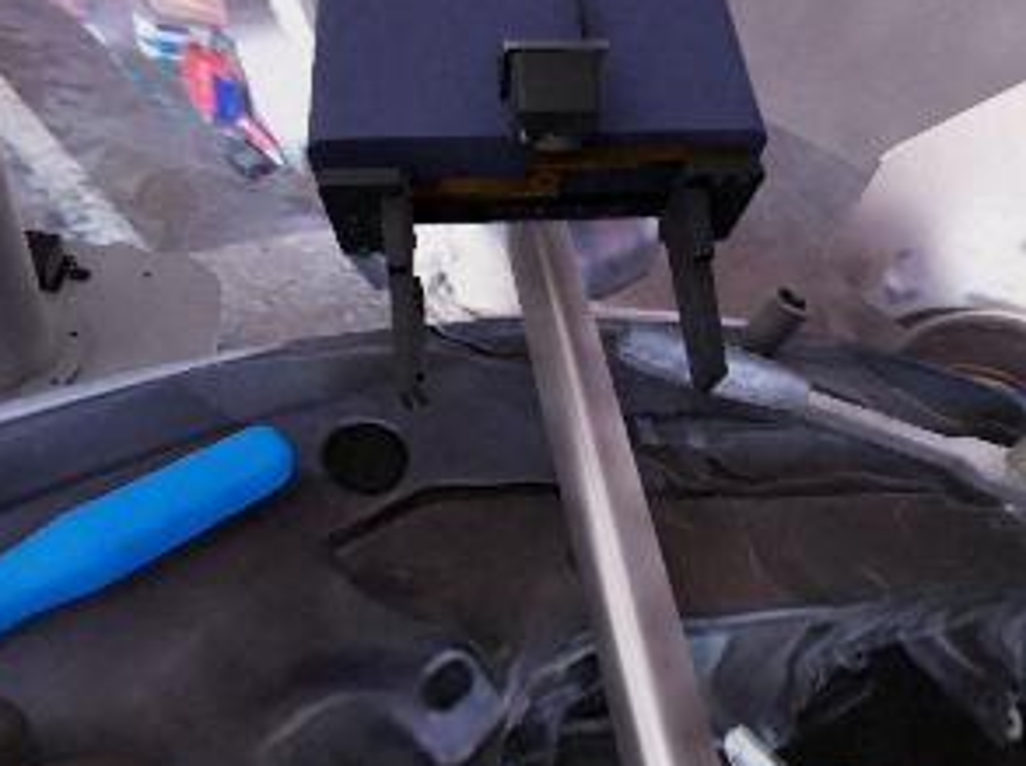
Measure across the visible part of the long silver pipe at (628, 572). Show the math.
Real span: about 3.2 cm
Edges: (581, 585), (663, 563)
Apparent span = sqrt((663 - 581)^2 + (585 - 563)^2) = 85 px
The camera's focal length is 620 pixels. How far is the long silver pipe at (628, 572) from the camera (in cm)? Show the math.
Distance = focal length * real span / apparent span = 620 * 3.2 / 85 = 23.3 cm
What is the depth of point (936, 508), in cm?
32.5
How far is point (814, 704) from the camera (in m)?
0.324
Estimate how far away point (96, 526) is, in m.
0.178
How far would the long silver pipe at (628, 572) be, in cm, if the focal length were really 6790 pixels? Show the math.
Distance = focal length * real span / apparent span = 6790 * 3.2 / 85 = 255.6 cm
